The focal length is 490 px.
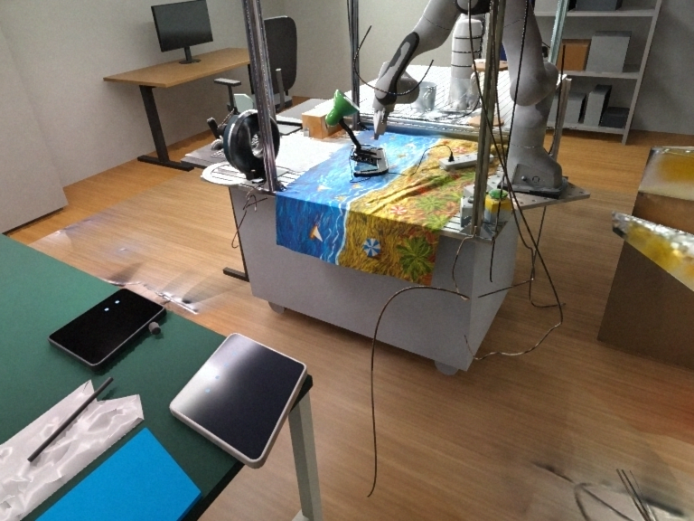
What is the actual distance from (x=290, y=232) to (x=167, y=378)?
882mm

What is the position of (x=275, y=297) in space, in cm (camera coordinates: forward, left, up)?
(226.0, 33.1, -16.9)

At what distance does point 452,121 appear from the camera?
2246 millimetres

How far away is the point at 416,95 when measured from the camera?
1.785 metres

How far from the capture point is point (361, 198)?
1748 millimetres

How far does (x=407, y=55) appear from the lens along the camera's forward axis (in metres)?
1.640

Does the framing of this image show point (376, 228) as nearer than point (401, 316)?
Yes

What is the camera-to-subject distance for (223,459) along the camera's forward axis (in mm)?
858

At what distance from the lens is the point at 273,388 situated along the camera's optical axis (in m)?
0.967

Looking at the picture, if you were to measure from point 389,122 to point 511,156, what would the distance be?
826 mm

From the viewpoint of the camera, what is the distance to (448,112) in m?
2.337

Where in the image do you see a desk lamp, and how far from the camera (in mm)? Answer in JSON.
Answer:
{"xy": [342, 108], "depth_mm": 1860}

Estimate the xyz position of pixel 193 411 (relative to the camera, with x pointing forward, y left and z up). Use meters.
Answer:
(0.929, 0.290, -0.285)

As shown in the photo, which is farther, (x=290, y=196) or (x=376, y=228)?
(x=290, y=196)

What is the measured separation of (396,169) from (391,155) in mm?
169

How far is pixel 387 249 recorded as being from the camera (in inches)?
64.37

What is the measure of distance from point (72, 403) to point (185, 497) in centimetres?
35.5

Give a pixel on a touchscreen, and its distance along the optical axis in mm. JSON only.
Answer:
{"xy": [257, 408], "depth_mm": 926}

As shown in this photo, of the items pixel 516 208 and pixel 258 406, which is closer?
pixel 258 406
